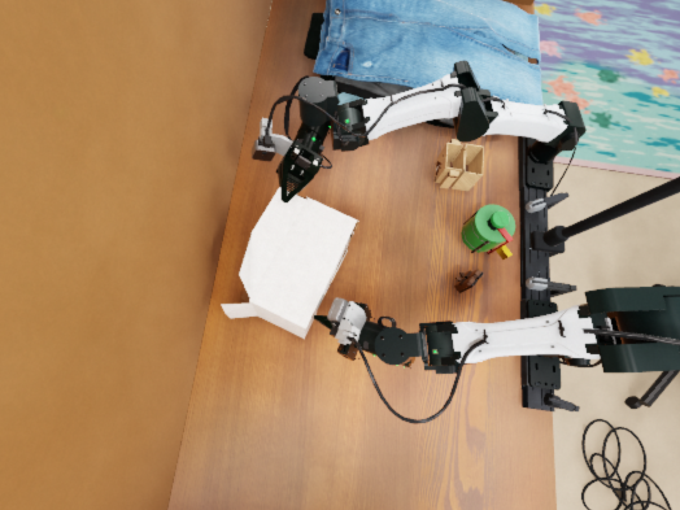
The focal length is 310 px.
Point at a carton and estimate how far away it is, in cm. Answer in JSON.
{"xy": [286, 253], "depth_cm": 60.9}
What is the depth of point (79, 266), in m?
0.318
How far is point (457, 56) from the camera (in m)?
0.867
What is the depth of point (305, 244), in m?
0.616
